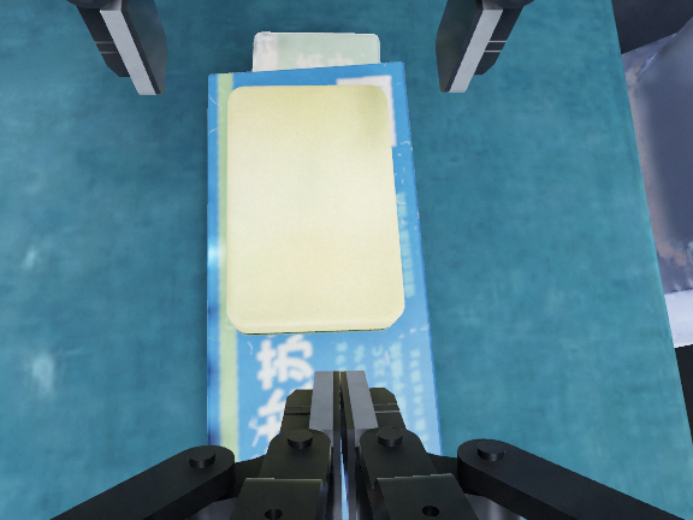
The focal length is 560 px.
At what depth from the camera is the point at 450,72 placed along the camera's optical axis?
164 millimetres

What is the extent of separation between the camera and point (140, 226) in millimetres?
332

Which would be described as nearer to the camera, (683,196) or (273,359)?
(273,359)

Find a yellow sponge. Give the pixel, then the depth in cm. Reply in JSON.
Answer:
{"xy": [295, 253], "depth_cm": 23.0}

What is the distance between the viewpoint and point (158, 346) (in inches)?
12.34

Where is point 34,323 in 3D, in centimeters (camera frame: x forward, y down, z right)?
(31.1, 3.6, -17.9)

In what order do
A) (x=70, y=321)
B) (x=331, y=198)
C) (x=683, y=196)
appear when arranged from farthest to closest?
(x=683, y=196)
(x=70, y=321)
(x=331, y=198)

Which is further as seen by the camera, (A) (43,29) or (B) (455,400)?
(A) (43,29)

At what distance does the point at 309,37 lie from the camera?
33.3 centimetres

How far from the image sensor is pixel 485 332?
0.331 meters

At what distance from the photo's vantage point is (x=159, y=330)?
0.316 m

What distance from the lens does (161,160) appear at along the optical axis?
0.345 metres

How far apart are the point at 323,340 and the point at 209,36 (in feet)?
0.786

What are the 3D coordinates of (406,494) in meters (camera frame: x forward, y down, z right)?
(0.083, 0.035, 0.009)

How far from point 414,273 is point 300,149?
0.077 metres

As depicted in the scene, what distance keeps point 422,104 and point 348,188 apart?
0.518 feet

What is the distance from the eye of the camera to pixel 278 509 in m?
0.079

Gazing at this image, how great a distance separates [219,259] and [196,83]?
164 millimetres
